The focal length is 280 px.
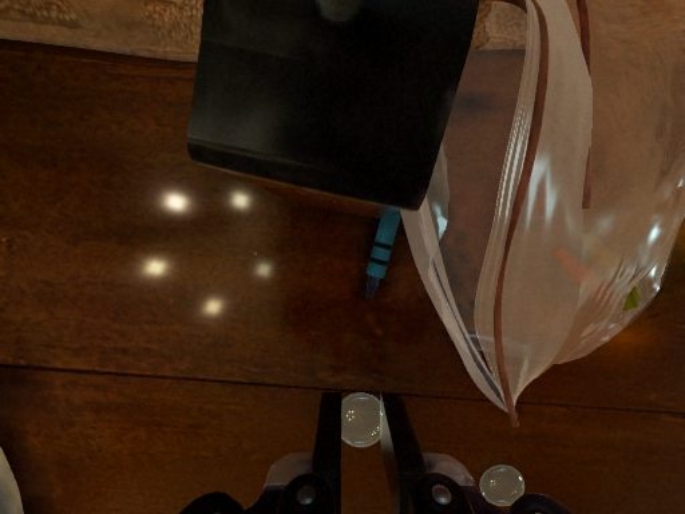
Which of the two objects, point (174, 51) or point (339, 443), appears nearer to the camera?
point (339, 443)

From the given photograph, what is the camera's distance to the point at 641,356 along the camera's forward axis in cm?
12.9

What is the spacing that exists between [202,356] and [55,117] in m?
0.12

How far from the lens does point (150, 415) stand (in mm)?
133

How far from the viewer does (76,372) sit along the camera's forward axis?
131 mm

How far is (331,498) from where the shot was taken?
0.198 ft

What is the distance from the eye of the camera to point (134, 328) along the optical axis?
5.08 inches

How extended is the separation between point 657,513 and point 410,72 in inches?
9.12

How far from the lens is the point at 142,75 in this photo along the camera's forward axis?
0.12 metres

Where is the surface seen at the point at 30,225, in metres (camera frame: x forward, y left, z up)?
(0.124, 0.140, 0.014)

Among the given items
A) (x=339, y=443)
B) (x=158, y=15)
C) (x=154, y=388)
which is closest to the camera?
(x=339, y=443)

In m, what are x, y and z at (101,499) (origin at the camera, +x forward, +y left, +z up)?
(0.138, 0.120, -0.121)

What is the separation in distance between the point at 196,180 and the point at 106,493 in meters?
0.16

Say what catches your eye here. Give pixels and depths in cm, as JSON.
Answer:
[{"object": "small clear ball", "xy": [355, 422], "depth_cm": 9.9}]

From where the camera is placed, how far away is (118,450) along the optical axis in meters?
0.14

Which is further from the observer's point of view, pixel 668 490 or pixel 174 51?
pixel 668 490

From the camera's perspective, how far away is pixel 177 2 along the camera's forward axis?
105 mm

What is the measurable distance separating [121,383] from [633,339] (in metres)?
0.24
